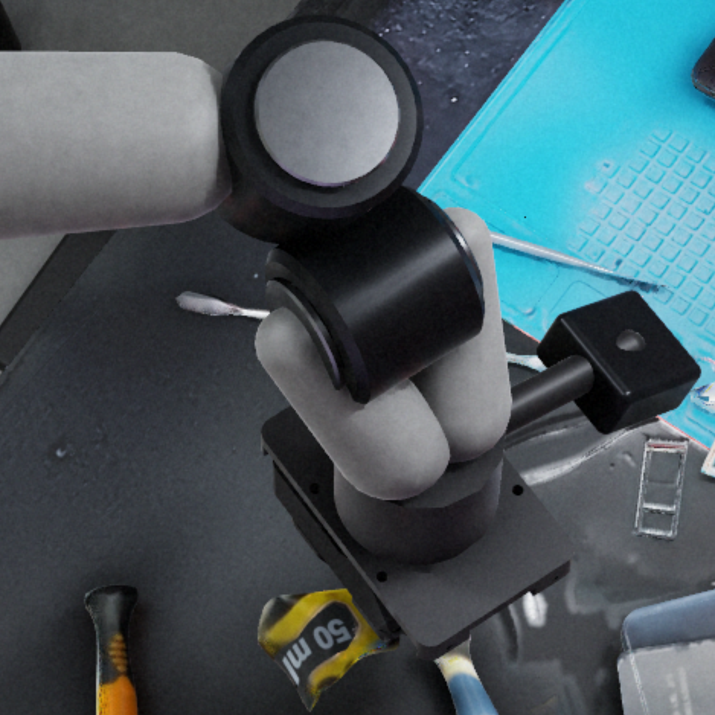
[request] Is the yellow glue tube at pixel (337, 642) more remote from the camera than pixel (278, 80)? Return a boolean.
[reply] True
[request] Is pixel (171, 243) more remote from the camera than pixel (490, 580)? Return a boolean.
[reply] True
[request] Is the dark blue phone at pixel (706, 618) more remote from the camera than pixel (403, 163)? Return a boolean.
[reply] True
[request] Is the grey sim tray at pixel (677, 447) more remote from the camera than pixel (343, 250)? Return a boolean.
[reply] True
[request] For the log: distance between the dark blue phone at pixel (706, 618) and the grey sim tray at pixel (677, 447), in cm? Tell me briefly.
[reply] They're about 8 centimeters apart.
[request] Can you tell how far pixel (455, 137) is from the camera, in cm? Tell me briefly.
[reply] Close to 138 centimeters.
